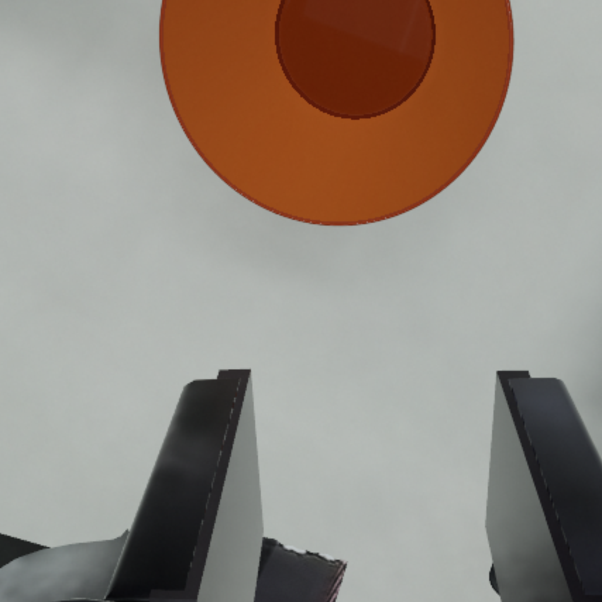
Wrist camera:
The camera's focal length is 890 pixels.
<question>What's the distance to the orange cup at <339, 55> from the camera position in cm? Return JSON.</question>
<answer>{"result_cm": 27.2}</answer>
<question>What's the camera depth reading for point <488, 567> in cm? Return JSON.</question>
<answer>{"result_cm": 32.8}</answer>
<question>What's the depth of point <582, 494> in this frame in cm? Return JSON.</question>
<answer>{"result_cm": 7.1}</answer>
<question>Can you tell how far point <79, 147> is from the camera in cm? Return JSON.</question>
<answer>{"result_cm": 29.4}</answer>
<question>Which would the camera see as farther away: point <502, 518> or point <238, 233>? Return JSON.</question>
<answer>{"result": "point <238, 233>"}</answer>
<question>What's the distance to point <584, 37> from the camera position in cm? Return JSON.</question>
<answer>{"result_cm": 26.5}</answer>
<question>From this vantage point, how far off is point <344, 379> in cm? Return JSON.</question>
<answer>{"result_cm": 31.0}</answer>
